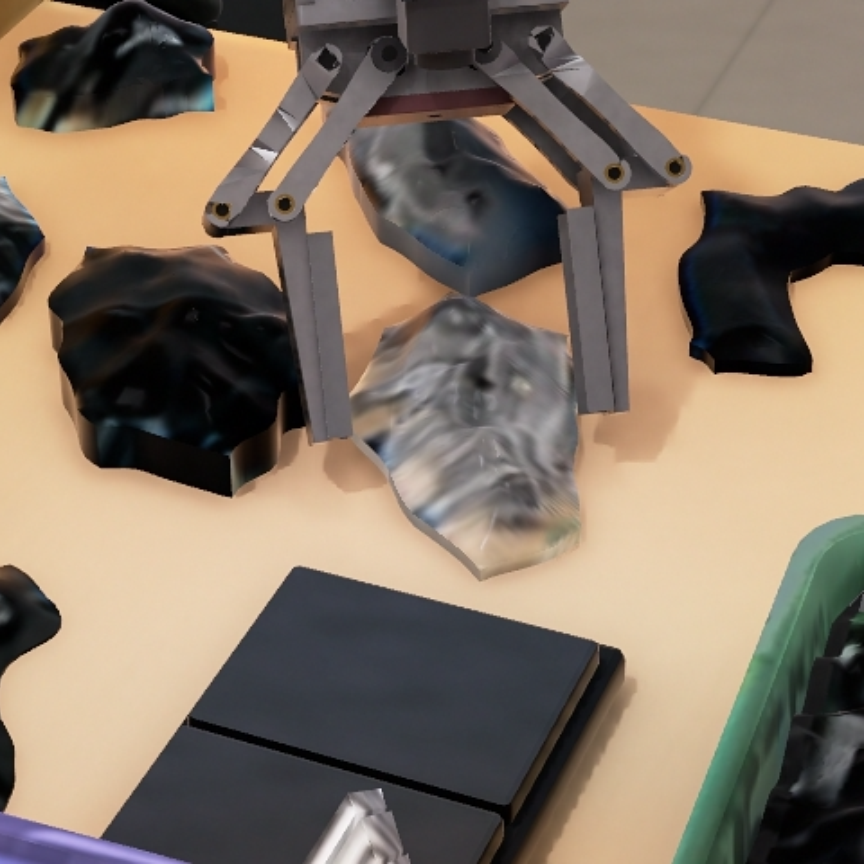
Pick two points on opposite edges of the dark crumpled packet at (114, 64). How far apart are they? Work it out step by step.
True size ≈ 7.8 cm
Opposite edges: (11, 81), (215, 48)
Apparent size = √((215 − 11)² + (81 − 48)²) = 207 px
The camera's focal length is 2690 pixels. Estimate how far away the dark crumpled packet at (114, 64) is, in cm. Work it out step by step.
Distance from the camera = focal length × true size ÷ apparent size = 2690 × 7.8 ÷ 207 = 101.4 cm
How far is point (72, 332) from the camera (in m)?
0.85
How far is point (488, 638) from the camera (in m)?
0.72
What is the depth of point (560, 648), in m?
0.71
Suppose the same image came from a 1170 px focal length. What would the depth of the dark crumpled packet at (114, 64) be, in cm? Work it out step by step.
Distance from the camera = focal length × true size ÷ apparent size = 1170 × 7.8 ÷ 207 = 44.1 cm
